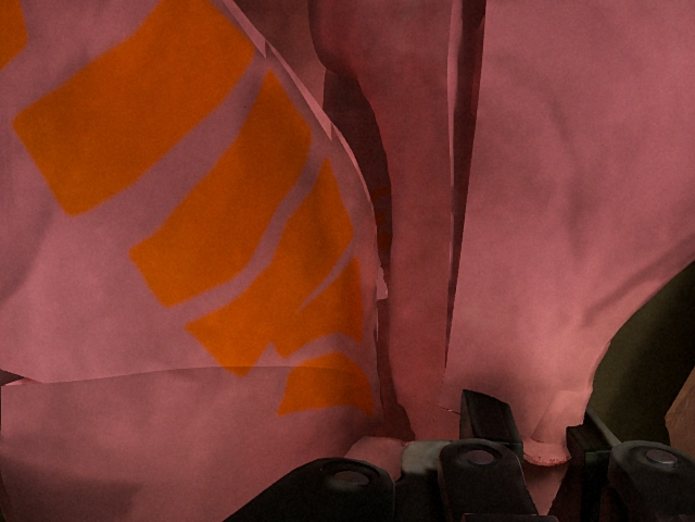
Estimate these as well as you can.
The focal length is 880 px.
<question>What distance is there between the spot at column 251, row 66 and the spot at column 521, row 74? (Unit: cm) A rough figure will do.</question>
<answer>5 cm.</answer>
<question>From the spot at column 593, row 238, how far is the spot at column 241, row 144? (Unit: cm) A rough figure will do.</question>
<answer>6 cm.</answer>
<question>How far is the spot at column 620, row 308 from the spot at column 192, row 444? (Unit: cm) A rough figure will do.</question>
<answer>9 cm.</answer>
<question>Depth estimate for the spot at column 593, row 238, please. (Unit: cm) A rough figure will do.</question>
<answer>14 cm.</answer>
<question>Is the spot at column 678, row 361 at a shallower depth than the spot at column 192, row 444? (Y/N)</question>
<answer>N.</answer>
